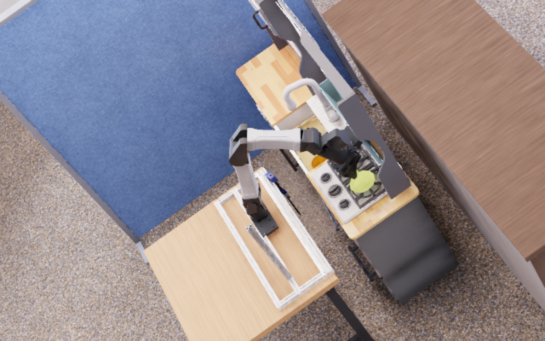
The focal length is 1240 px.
sensor-to-black bar handle at (352, 250) distance = 479 centimetres
the spot at (77, 199) vs the spot at (335, 203) farther = The spot at (77, 199)
Euclidean distance the spot at (253, 180) to the green plate at (362, 181) = 39 centimetres
measured distance the black bar handle at (352, 250) to the tap spout at (289, 101) = 65 centimetres
depth reading for the tap spout at (289, 101) = 456 centimetres
